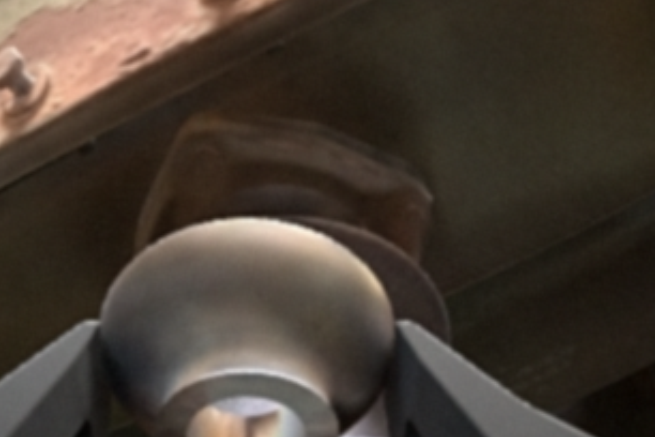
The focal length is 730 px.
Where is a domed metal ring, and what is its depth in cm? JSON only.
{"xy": [326, 320], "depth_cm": 8.9}
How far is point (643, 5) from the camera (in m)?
0.31
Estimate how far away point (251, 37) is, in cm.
26.3
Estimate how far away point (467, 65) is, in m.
0.32
